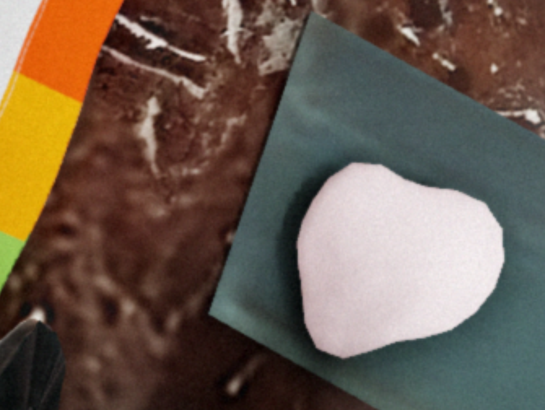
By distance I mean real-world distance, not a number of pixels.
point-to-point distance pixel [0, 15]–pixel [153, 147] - 5.5 cm.
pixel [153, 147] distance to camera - 19.4 cm.
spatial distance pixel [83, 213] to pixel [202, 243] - 3.7 cm.
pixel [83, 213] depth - 19.3 cm.
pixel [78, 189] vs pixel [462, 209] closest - Pixel [462, 209].
